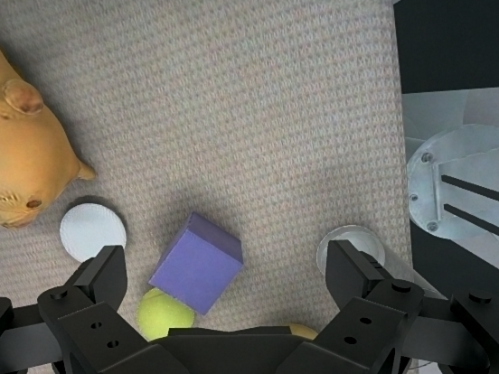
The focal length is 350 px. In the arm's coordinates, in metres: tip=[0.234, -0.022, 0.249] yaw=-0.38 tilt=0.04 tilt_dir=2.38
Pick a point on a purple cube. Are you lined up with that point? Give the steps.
Purple cube: pixel (202, 252)
Where the gripper would land: (228, 166)
Error right in the picture ≈ -0.027 m
Error up in the picture ≈ -0.071 m
Picture right, in the arm's axes = (cos(yaw), sin(yaw)) = (cos(-0.38), sin(-0.38)) = (0.929, -0.371)
Picture up, in the arm's axes = (-sin(yaw), cos(yaw)) = (0.371, 0.929)
Move = error right × picture right + error up × picture up = -0.027 × (0.929, -0.371) + (-0.071) × (0.371, 0.929) = (-0.051, -0.056) m
Goal = tip + move = (0.234, -0.022) + (-0.051, -0.056) = (0.183, -0.078) m
Distance to move = √((-0.051)² + (-0.056)²) = 0.076 m
Lined up (within 0.02 m)? 0.076 ≥ 0.02, so no
